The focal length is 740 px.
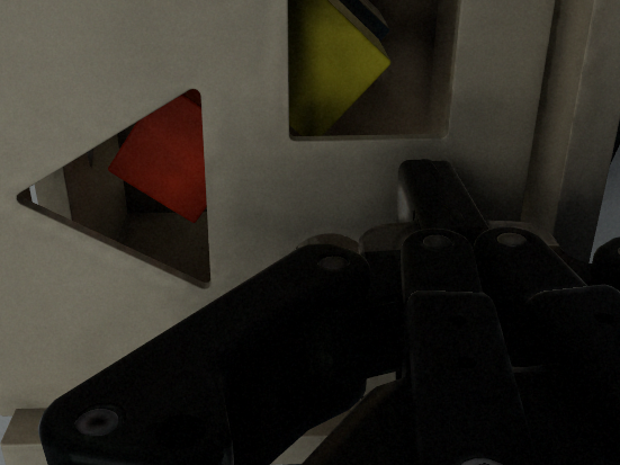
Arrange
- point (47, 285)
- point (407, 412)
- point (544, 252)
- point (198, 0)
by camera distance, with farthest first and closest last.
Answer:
point (47, 285) → point (198, 0) → point (544, 252) → point (407, 412)

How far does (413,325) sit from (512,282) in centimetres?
2.4

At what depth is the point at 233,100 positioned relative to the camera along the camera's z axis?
0.520 ft

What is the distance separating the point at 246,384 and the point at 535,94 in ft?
0.316

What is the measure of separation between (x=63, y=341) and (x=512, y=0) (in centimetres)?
13.1

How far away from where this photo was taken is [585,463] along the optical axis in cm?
8.3

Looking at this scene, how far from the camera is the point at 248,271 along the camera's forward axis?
17.7cm

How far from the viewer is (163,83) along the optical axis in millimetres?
156

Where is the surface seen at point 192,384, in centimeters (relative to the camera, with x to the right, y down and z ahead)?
(-1.5, 1.9, 9.2)

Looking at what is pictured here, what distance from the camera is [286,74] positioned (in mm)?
157

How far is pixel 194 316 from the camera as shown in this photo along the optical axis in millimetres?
105

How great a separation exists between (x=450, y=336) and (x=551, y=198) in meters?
0.078

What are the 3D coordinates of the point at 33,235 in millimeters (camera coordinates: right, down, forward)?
(-65, 1, 170)

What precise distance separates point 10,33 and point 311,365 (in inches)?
3.59

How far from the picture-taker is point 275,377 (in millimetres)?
108

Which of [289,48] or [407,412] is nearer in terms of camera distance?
[407,412]

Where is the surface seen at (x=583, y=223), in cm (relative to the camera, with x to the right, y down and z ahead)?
(5.8, -0.2, 16.0)

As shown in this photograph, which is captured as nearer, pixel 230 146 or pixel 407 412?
pixel 407 412

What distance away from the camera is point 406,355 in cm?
10.4

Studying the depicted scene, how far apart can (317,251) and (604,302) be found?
0.044 m

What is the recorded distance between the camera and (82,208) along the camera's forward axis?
0.233 metres

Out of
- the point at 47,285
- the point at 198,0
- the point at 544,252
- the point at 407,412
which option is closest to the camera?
the point at 407,412

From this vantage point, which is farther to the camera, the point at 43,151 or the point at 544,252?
the point at 43,151
